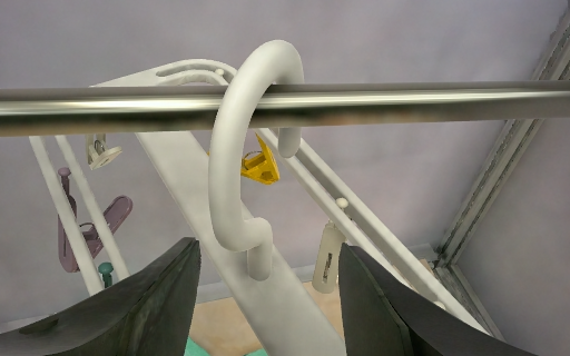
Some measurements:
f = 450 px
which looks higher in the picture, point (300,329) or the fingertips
the fingertips
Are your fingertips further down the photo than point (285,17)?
yes
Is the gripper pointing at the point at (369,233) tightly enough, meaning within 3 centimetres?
no
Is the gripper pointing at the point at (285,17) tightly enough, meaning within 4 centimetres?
no
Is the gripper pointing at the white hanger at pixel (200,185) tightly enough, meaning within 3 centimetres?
no
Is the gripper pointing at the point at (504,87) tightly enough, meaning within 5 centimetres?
no
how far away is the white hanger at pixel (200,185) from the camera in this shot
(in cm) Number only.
22
